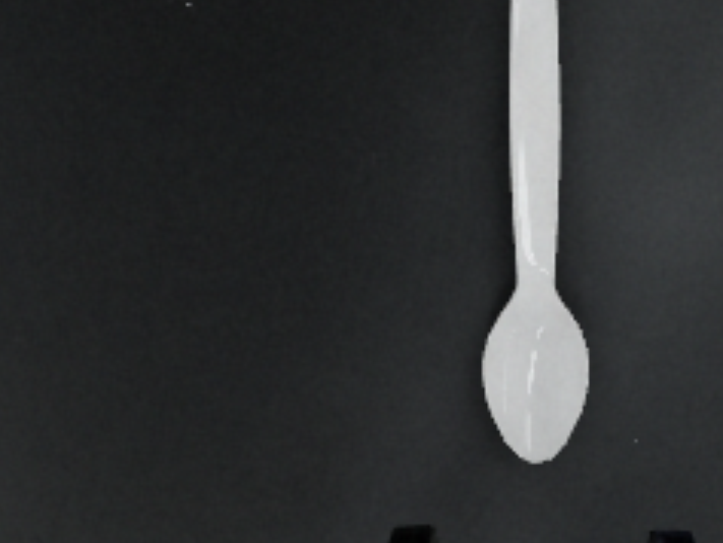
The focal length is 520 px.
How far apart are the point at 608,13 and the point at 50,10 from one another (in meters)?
0.146

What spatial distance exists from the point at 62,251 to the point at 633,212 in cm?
17.0

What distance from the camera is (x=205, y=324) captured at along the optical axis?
0.190 meters

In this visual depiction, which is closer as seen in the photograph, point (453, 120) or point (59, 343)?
point (453, 120)

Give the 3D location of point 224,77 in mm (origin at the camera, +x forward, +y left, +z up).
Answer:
(155, 33, 53)

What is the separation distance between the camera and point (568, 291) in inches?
5.80

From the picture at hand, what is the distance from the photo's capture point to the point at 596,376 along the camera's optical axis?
15.6 cm

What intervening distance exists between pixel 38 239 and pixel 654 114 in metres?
0.184

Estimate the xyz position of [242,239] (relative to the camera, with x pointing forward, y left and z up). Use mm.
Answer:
(173, 30, 11)

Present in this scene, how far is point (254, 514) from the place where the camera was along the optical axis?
0.217 meters

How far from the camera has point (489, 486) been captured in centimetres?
18.4

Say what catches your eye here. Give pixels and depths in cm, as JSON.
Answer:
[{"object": "white plastic spoon", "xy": [520, 379], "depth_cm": 16.0}]

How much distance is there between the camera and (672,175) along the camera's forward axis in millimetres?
124

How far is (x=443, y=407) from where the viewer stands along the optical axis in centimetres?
17.7

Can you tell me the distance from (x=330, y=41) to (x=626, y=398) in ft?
0.452

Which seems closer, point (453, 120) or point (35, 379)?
point (453, 120)

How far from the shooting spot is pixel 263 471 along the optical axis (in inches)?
8.19

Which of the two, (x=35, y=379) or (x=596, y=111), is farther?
(x=35, y=379)
